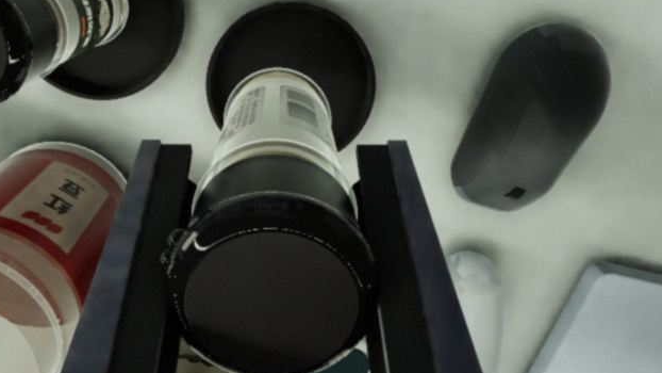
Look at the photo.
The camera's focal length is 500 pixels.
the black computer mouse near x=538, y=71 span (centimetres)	10.3
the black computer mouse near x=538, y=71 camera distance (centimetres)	23.2
